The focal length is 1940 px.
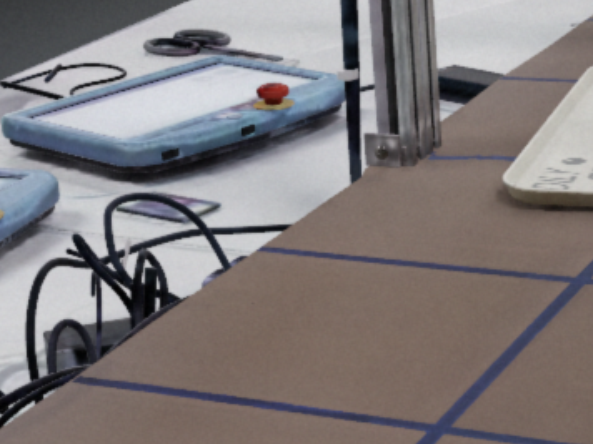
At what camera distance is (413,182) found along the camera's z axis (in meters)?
1.512

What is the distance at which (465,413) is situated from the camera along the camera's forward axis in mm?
1097

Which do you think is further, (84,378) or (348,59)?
(348,59)

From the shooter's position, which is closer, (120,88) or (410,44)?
(410,44)

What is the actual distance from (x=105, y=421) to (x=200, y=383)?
7.0 cm

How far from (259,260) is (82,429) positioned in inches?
11.20

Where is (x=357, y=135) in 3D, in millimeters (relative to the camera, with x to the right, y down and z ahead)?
(49, -69, 1559)

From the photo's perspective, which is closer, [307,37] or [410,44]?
[410,44]

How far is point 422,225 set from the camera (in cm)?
141.2

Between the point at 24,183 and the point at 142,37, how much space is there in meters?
0.742

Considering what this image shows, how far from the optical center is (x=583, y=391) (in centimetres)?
111.3

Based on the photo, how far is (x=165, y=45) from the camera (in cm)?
238.3

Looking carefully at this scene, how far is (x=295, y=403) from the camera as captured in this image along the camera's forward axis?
112.8cm

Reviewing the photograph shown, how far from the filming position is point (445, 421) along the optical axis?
1088 millimetres

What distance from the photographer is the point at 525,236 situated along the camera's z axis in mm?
1372

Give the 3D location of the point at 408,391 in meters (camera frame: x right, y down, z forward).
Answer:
(0.065, 0.099, 1.132)

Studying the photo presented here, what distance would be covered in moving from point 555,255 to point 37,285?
35.7 centimetres

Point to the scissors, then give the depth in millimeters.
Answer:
(192,47), 2323 millimeters
